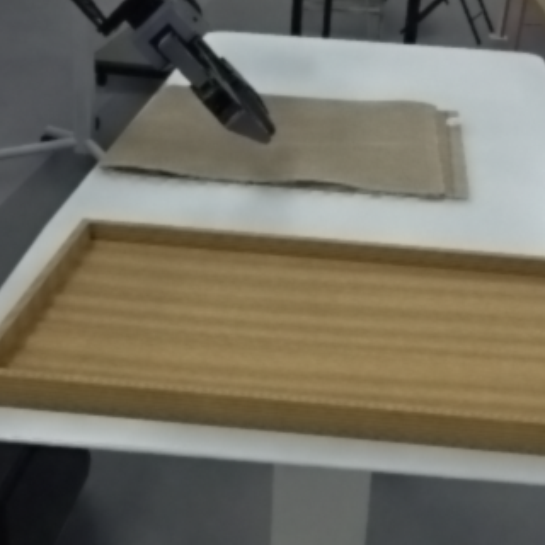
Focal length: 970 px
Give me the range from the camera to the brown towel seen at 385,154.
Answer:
112.1 centimetres
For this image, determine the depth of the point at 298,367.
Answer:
70.3 centimetres
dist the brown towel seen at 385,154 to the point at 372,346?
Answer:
43.9 centimetres
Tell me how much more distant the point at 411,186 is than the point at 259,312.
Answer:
26.1 centimetres
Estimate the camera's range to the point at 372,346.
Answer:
73.1 centimetres
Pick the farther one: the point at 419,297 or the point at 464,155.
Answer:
the point at 464,155
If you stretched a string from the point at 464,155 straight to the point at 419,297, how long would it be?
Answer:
38.2 centimetres
